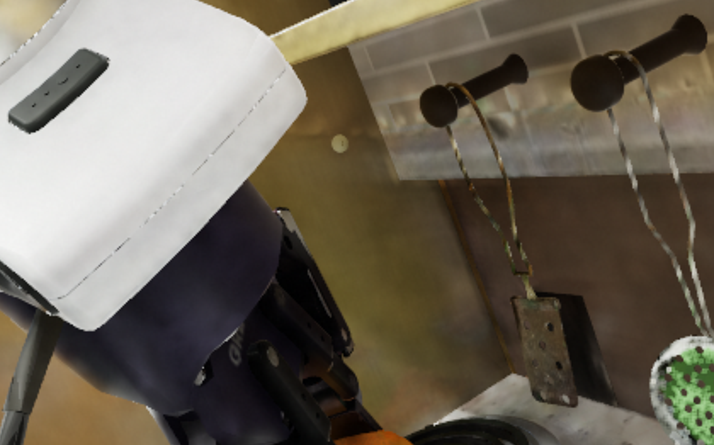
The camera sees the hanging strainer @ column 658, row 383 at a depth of 319 mm.
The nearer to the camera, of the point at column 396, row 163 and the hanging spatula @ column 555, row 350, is the hanging spatula @ column 555, row 350.
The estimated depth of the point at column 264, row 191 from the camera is 483 mm.
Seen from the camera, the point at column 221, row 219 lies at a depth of 228 mm.
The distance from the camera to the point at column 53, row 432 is 439 mm.
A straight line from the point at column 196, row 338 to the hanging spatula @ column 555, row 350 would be 202 mm long.
